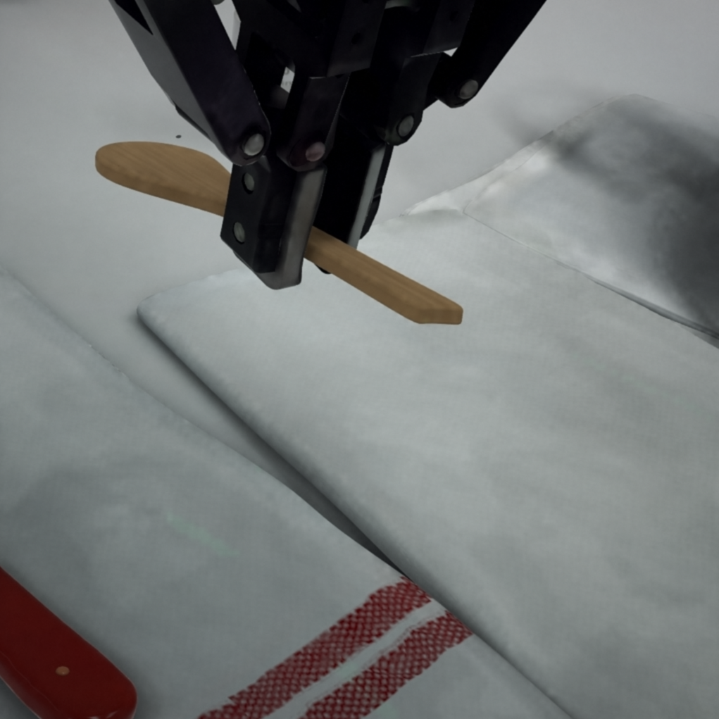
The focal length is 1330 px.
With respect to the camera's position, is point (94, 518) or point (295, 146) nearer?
point (295, 146)

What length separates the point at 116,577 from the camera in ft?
1.087

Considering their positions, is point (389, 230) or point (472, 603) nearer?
point (472, 603)

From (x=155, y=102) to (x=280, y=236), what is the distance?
29.5 centimetres

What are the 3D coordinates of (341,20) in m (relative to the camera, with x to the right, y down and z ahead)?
(-0.003, -0.065, 0.256)

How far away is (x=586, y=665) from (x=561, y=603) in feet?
0.068

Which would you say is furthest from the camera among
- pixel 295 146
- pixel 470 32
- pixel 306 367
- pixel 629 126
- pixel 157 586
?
pixel 629 126

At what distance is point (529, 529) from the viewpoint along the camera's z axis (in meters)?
0.360

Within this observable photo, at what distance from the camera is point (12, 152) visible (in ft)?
1.731

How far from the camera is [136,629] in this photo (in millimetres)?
319

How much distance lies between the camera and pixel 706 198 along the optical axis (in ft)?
1.787

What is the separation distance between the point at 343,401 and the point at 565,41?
35.1cm

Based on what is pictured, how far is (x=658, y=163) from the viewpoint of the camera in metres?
0.563

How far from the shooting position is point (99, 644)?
0.314 metres

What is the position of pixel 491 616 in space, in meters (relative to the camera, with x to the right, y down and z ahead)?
(0.033, 0.064, 0.332)

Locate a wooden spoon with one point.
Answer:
(151, 165)

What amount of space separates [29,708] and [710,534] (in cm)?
18.7

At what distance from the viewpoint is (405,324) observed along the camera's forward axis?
436mm
